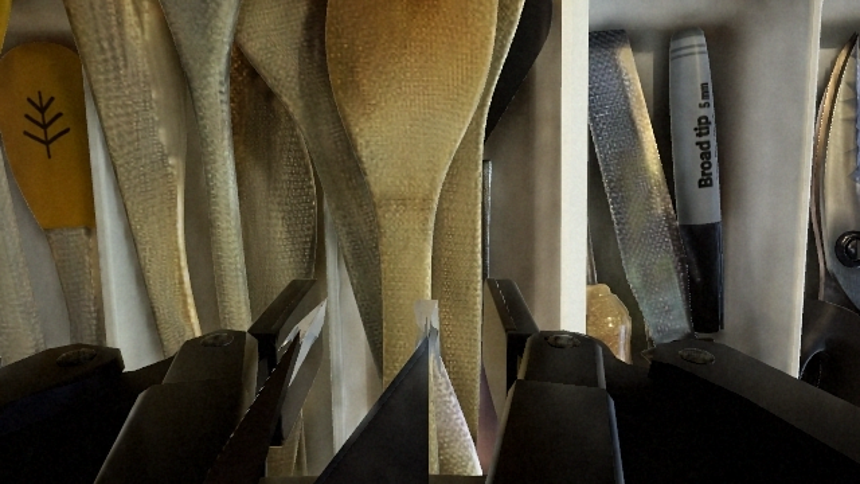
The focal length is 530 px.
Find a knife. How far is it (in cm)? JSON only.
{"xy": [624, 180], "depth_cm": 24.2}
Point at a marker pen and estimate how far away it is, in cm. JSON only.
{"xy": [688, 113], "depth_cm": 23.8}
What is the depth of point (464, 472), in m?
0.221
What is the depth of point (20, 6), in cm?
21.5
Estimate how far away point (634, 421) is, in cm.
7.6
